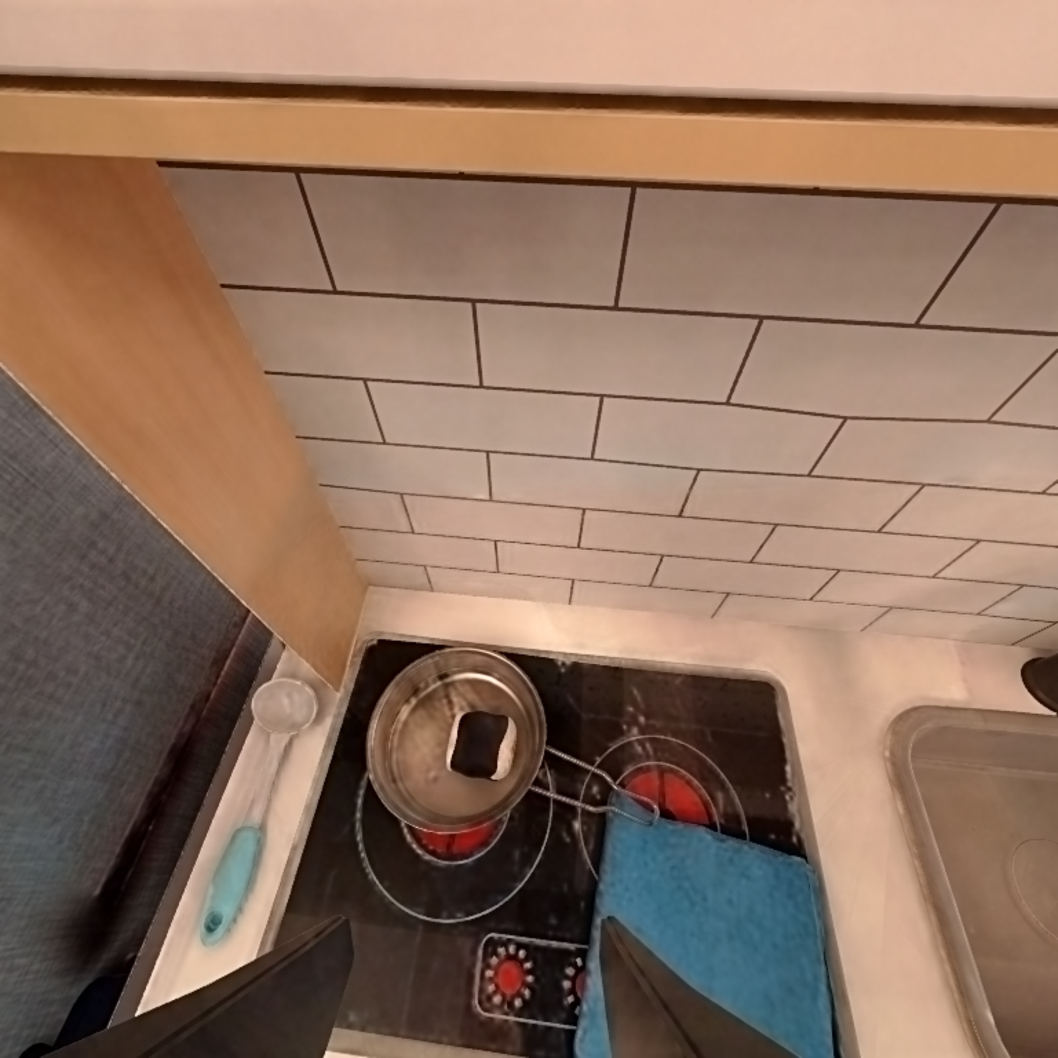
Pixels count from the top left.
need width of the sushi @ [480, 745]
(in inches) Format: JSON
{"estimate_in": 1.4}
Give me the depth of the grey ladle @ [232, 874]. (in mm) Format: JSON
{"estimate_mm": 254}
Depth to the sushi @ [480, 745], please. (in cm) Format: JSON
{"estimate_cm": 26.4}
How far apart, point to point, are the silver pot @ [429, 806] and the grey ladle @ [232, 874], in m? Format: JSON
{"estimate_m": 0.102}
